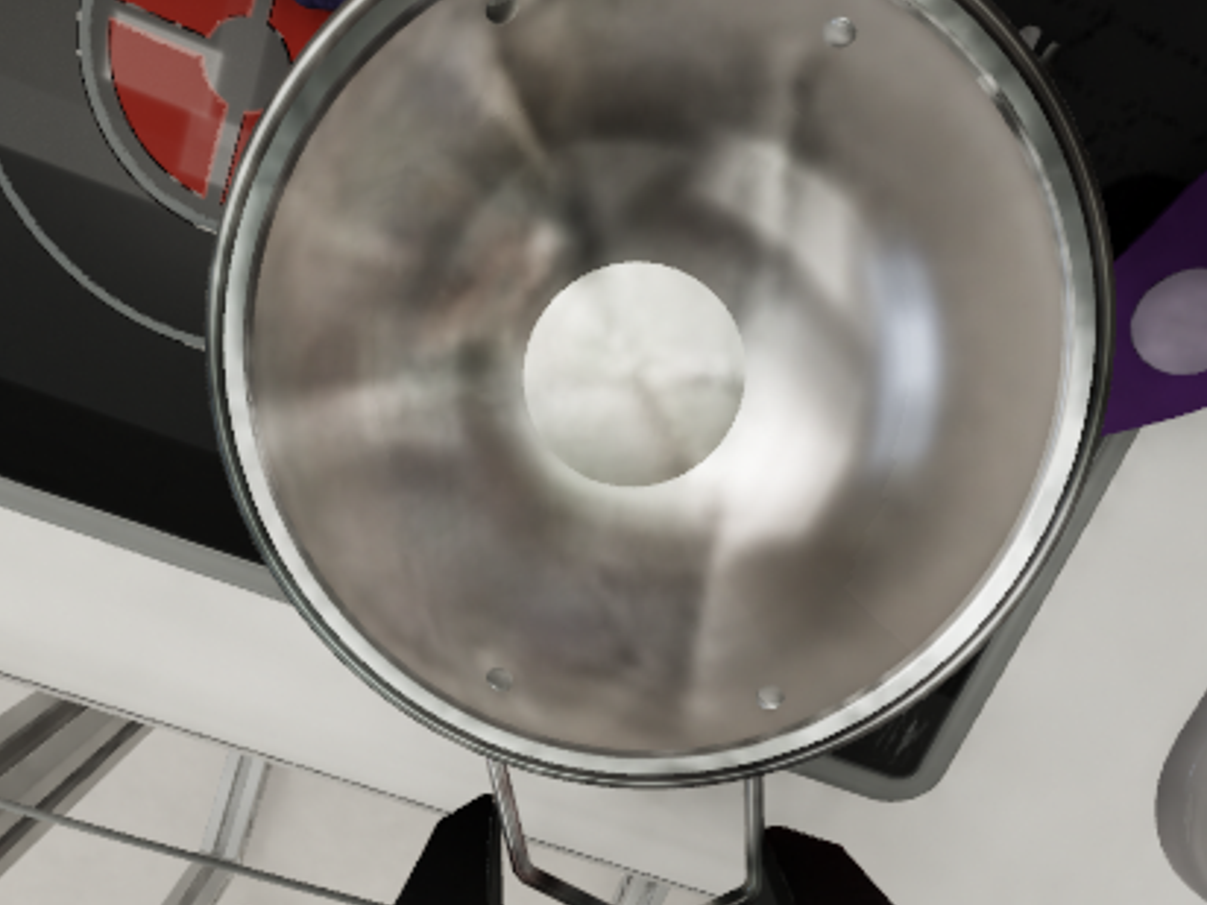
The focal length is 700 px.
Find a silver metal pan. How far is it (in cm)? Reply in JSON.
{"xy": [581, 396], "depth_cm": 10.5}
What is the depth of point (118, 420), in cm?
14.6
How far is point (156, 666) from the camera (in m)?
0.164
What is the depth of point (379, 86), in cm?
7.4
